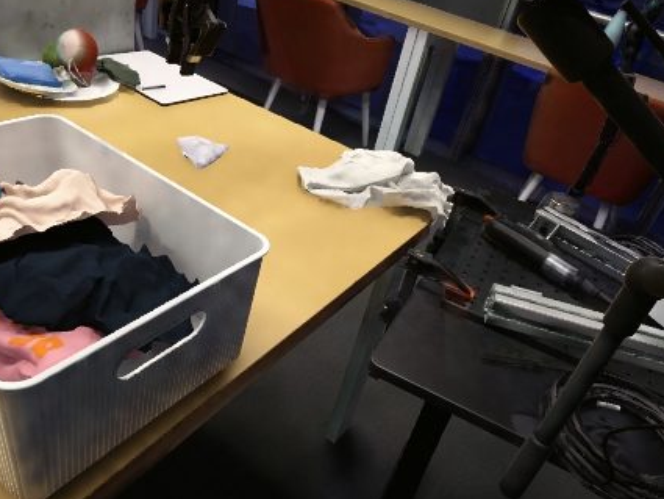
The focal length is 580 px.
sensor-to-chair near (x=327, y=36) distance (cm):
250.7
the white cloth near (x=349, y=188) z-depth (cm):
105.5
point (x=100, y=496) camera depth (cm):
50.9
